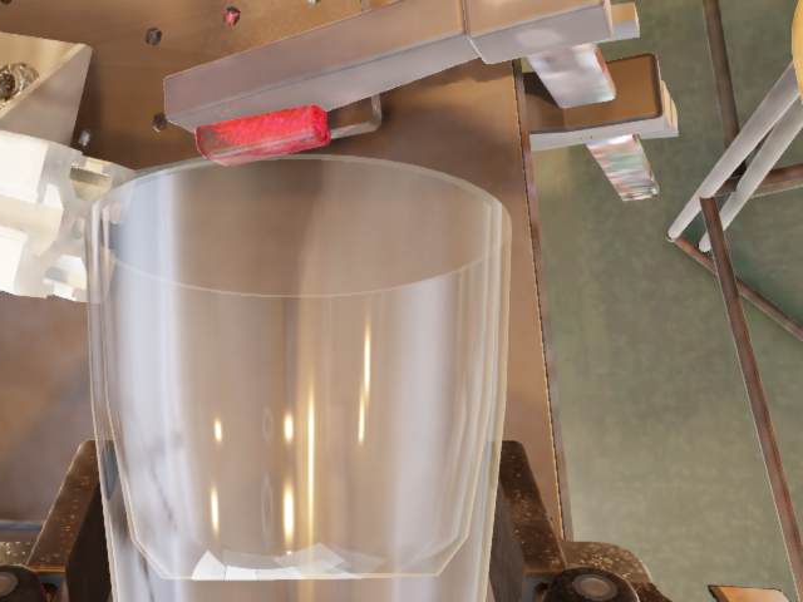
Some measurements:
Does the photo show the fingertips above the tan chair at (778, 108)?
No.

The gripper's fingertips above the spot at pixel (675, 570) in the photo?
Yes.

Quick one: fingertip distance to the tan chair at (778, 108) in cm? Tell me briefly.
Close to 35.4 cm.

